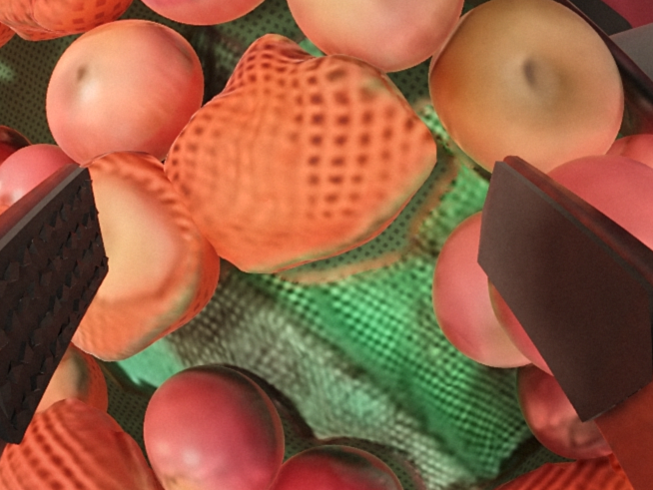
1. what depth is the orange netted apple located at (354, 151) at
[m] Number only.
0.170
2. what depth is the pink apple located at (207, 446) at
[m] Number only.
0.194
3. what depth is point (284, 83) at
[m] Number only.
0.178
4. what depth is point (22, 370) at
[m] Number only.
0.053
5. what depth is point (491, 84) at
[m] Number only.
0.154
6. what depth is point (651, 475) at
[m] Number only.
0.044
